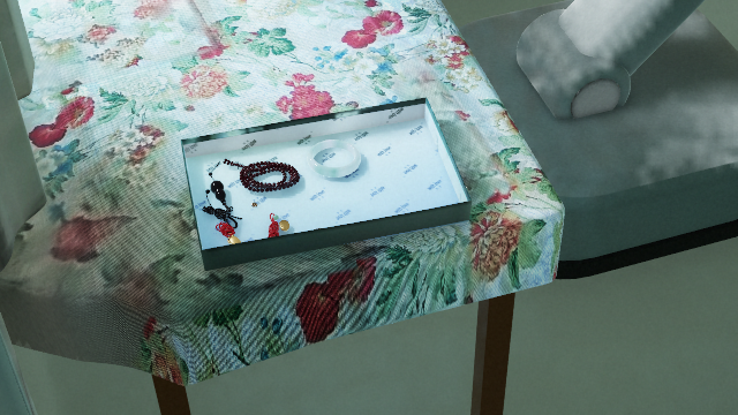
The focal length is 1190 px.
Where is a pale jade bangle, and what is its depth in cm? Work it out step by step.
Pixel: (347, 168)
Opposite edges: (306, 158), (360, 158)
Size in the image = 360 - 306 = 54 px
Physical size ≈ 7.2 cm
Depth = focal length * physical size / size in the image = 1190 * 7.2 / 54 = 158.7 cm
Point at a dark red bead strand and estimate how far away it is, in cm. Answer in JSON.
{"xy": [251, 183], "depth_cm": 154.7}
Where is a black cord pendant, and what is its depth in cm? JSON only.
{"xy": [213, 186], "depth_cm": 154.4}
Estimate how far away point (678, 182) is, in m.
2.115
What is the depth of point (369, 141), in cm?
162.3
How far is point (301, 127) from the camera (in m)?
1.615
